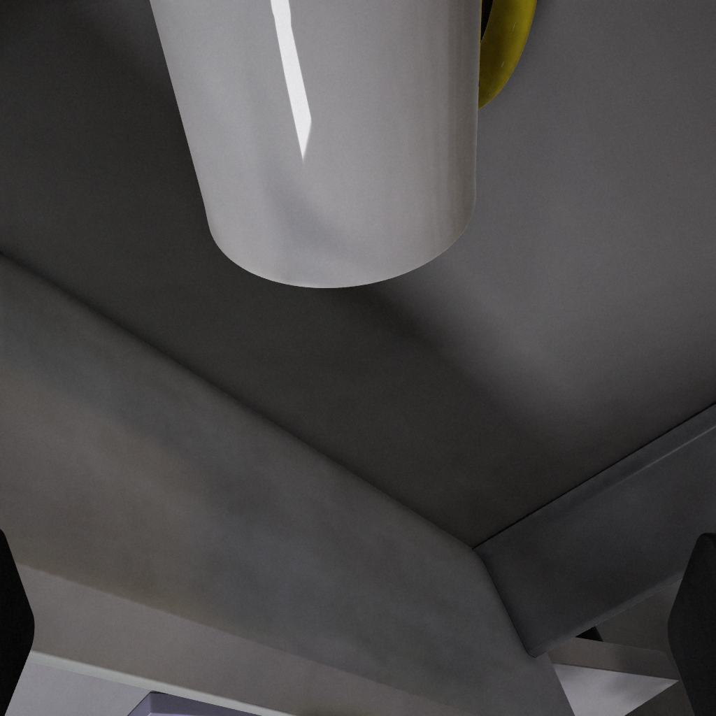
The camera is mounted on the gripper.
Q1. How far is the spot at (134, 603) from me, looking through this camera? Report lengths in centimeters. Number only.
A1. 21.8

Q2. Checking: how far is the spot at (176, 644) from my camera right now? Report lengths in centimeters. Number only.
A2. 23.0

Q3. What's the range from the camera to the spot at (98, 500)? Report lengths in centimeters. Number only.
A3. 23.1

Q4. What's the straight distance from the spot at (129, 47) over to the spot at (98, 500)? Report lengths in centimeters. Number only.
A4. 13.5

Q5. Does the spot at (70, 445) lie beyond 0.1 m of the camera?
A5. yes

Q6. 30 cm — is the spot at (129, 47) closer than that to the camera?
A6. yes

